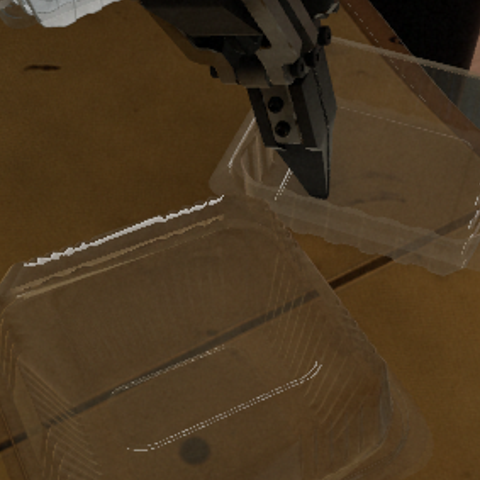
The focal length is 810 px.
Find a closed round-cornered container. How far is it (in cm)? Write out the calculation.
Position in the image: (226, 387)
Edges: (8, 477), (341, 302)
Apparent size = sqrt((341 - 8)^2 + (477 - 302)^2) = 376 px
Real size ≈ 9.5 cm
Depth = focal length * real size / apparent size = 810 * 9.5 / 376 = 20.5 cm
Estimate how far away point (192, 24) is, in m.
0.224
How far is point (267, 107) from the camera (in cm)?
27.0
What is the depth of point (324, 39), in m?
0.261
